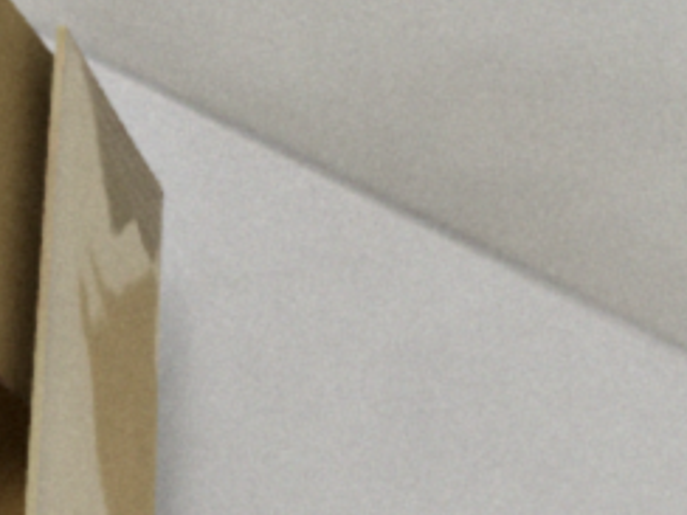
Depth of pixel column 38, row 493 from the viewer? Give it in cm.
43.4

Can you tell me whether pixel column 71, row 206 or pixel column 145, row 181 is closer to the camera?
pixel column 71, row 206

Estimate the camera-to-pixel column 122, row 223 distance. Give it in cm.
54.0

